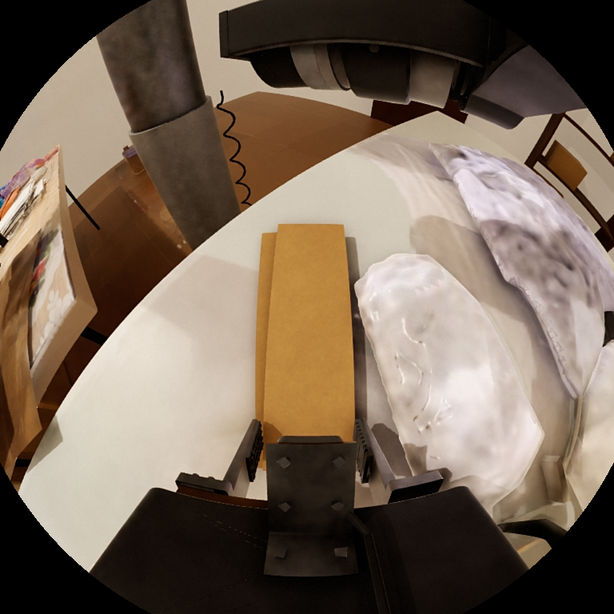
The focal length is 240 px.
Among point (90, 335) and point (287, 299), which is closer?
point (287, 299)

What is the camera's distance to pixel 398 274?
172 millimetres

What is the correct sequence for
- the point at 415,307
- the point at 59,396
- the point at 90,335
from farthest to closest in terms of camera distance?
the point at 59,396
the point at 90,335
the point at 415,307

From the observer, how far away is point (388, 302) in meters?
0.15

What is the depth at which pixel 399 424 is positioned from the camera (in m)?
0.13

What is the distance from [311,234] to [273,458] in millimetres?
192

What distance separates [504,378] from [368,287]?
123 millimetres

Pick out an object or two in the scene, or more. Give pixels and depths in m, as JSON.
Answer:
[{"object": "brown strip", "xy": [293, 355], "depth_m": 0.170}, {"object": "white plastic bag", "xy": [468, 373], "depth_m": 0.119}]

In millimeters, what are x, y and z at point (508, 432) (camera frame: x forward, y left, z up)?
(103, -136, -85)

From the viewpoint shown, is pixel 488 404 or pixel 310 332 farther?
pixel 310 332

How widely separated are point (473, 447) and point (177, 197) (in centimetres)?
57.3

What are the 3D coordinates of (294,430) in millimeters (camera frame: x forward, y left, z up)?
(149, 9, -85)

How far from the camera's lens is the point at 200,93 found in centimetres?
26.8

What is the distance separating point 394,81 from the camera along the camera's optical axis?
74 millimetres

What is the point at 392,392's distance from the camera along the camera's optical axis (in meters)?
0.14

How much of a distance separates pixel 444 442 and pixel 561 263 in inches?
10.07

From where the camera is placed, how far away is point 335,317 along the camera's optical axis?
182mm

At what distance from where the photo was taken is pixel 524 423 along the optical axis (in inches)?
4.20
